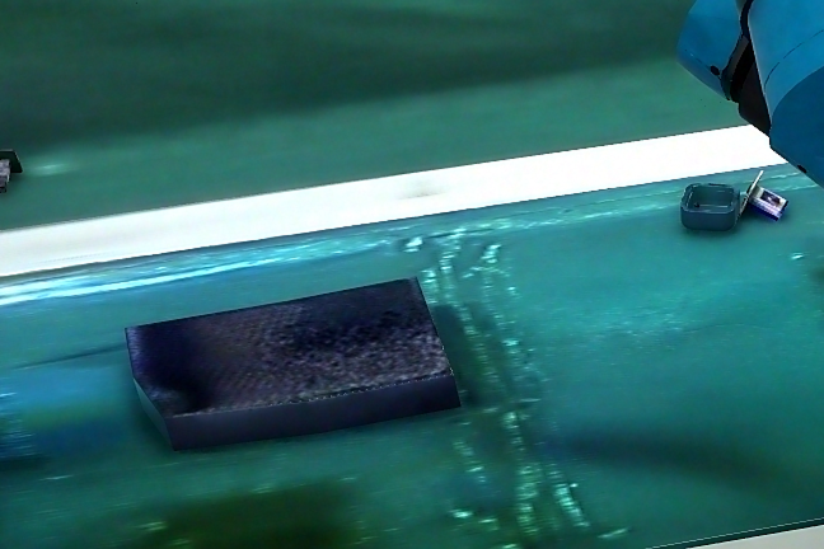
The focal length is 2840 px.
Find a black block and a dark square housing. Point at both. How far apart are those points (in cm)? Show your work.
Black block: at (285, 379), depth ≈ 145.3 cm
Dark square housing: at (696, 211), depth ≈ 157.7 cm
Gap across the image ≈ 23.7 cm
Depth gap = 157.7 − 145.3 = 12.4 cm
Total distance = √(gap across the image² + depth gap²) = √(23.7² + 12.4²) = 26.7 cm
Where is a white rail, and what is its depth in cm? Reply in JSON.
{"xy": [212, 221], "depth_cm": 162.5}
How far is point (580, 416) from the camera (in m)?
1.446
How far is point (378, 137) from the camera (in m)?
1.710
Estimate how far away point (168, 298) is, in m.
1.567
